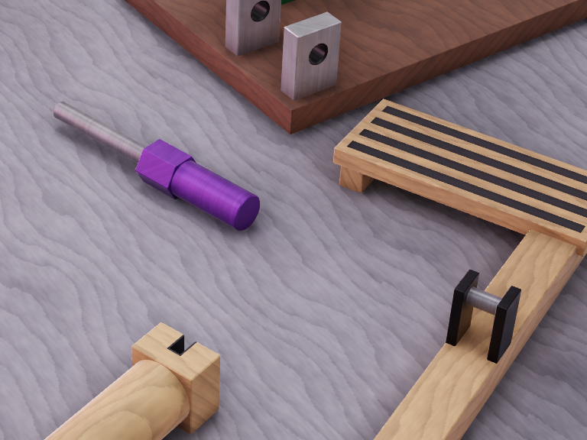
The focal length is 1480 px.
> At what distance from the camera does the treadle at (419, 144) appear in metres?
0.466 meters
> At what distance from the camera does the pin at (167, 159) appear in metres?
0.457 meters
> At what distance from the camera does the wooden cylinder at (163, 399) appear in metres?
0.371 meters
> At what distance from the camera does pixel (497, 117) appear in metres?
0.507 meters
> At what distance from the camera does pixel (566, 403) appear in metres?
0.401 meters
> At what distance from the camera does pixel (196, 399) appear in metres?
0.379 meters
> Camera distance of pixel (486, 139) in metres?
0.470 meters
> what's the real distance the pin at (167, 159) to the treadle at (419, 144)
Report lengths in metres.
0.079 meters
